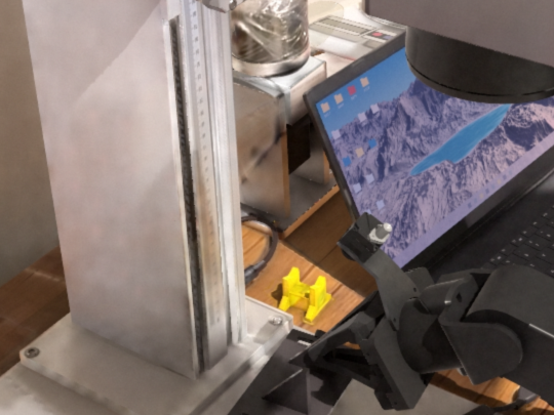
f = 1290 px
- What distance is the spot at pixel column 512, row 98 from the camera at? [cm] Reply in plain English.
- That's 59.9 cm.
- Distance of the black finned fixture plate located at column 302, row 413 from the lens? [cm] Reply in plain English.
- Approximately 100.3 cm.
- Tell me which of the spot at pixel column 214, row 217 and the black coiled cable located at column 254, row 270 sits nearer to the lens. Reply in plain English.
- Should be the spot at pixel column 214, row 217.
